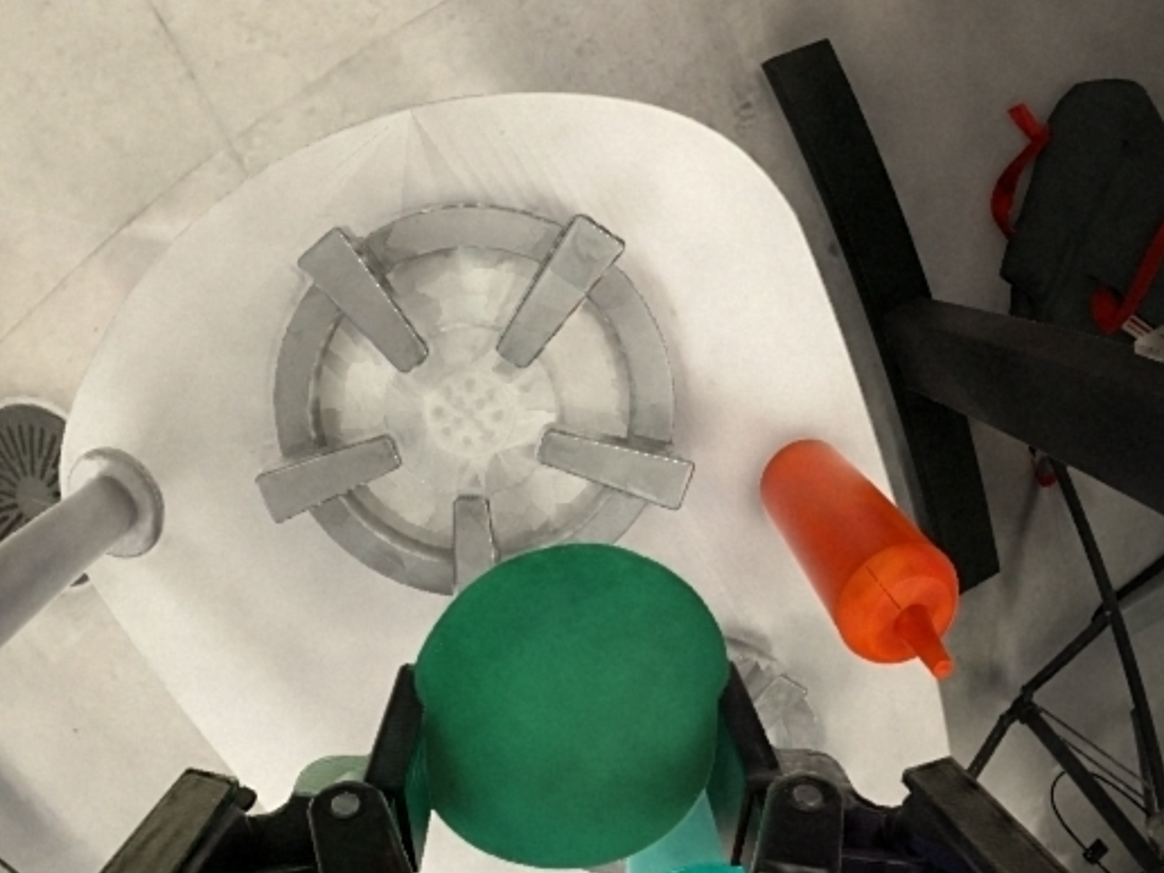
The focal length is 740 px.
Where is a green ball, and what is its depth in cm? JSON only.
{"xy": [560, 675], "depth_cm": 11.6}
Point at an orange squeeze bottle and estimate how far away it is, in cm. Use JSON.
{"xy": [815, 506], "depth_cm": 20.7}
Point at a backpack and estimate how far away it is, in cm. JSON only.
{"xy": [1120, 258], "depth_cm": 57.6}
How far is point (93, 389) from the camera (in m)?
0.237
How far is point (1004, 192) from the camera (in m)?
0.620
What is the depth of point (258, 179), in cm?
21.6
